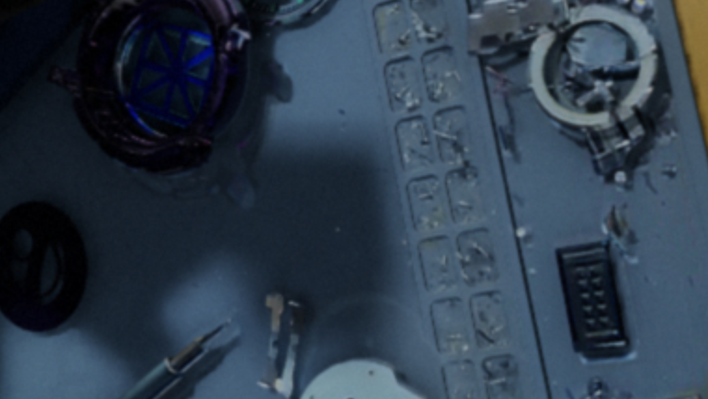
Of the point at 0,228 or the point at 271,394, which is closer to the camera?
the point at 271,394

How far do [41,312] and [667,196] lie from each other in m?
0.178

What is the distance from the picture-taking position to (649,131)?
22.6 centimetres

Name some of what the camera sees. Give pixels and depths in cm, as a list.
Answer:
- dark watch dial plate (47,226): 29.8 cm
- notched metal block (487,21): 23.5 cm
- purple watch case (136,92): 28.1 cm

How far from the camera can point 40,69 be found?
302 millimetres

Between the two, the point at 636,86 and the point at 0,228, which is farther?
the point at 0,228

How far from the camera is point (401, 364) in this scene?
0.253 metres

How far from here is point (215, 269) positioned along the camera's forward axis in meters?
0.276

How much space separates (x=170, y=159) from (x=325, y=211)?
0.042 meters

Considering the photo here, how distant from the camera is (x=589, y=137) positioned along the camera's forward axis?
228 millimetres

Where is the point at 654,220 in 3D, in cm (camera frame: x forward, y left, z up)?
(22.6, -6.6, -0.5)

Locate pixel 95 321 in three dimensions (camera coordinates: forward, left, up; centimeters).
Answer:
(29.4, 7.4, -3.5)

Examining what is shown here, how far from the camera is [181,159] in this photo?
0.263 m

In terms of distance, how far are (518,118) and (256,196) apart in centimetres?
7.3

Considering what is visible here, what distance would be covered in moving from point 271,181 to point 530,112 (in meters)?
0.071

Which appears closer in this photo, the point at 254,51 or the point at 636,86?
the point at 636,86

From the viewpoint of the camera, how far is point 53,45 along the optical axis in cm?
29.3

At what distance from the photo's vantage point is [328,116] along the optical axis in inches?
10.26
